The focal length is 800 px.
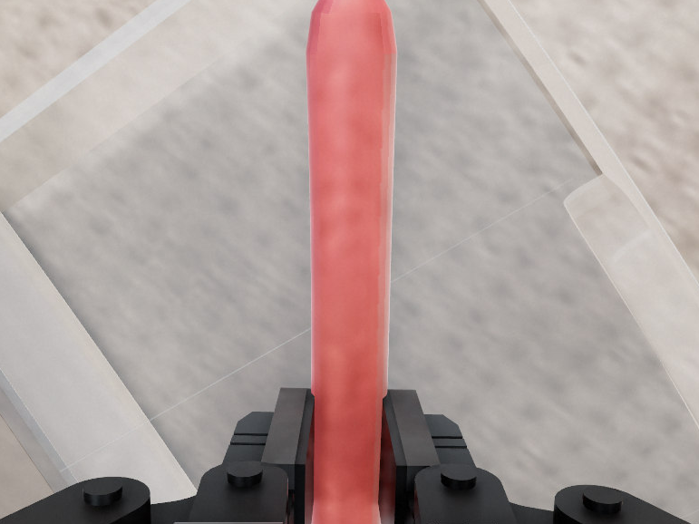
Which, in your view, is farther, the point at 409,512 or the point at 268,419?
the point at 268,419

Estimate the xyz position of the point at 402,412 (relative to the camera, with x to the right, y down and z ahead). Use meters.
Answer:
(0.009, 0.026, 0.139)

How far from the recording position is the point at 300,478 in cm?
11.8

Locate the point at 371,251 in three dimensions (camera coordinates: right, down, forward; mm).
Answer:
(4, -2, 134)

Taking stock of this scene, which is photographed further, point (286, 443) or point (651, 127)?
point (651, 127)

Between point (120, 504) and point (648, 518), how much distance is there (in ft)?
0.22

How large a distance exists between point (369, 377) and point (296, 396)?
0.047 ft

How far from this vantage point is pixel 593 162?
16.2cm

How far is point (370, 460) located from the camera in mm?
147

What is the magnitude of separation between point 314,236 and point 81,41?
80 millimetres

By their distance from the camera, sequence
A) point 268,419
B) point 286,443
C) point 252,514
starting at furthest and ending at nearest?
point 268,419 → point 286,443 → point 252,514

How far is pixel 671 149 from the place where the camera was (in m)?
0.16

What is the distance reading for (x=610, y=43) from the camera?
0.16m

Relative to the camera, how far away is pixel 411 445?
0.12 m

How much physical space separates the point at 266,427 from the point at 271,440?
0.61 inches

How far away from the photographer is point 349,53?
0.12 metres

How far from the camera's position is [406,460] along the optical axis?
0.12 metres
